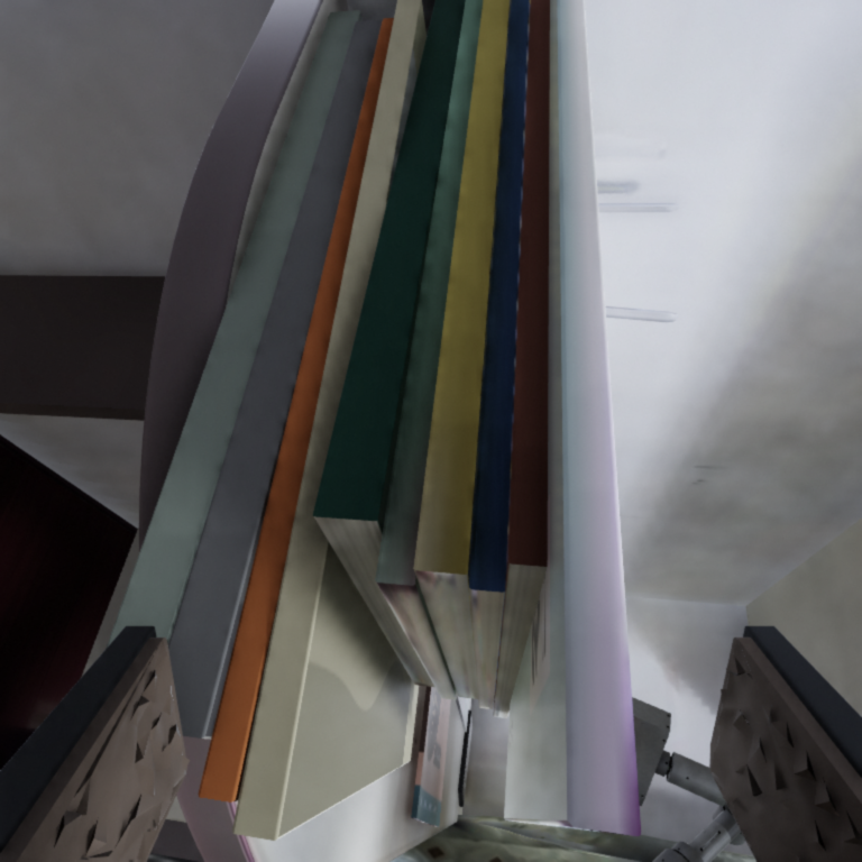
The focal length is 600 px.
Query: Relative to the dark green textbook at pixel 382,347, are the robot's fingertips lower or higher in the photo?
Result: lower
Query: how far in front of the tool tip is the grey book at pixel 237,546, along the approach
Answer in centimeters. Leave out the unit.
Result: 5.2
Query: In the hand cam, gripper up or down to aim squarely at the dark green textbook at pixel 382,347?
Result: up
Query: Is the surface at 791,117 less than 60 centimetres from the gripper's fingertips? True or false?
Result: true
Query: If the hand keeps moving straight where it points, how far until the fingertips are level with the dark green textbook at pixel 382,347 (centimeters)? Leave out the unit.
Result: 7.4
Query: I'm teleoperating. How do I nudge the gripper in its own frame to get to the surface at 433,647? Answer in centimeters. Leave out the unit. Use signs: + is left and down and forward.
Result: (0.2, 4.7, 7.2)
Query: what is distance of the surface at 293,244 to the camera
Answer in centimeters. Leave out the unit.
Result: 18.4
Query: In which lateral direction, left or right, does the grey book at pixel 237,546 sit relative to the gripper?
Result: left
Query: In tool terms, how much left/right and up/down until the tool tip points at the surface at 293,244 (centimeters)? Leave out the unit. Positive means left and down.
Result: (4.5, -6.2)
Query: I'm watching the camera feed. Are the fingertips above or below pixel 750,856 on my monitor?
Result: above
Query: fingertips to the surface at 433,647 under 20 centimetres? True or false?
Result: true
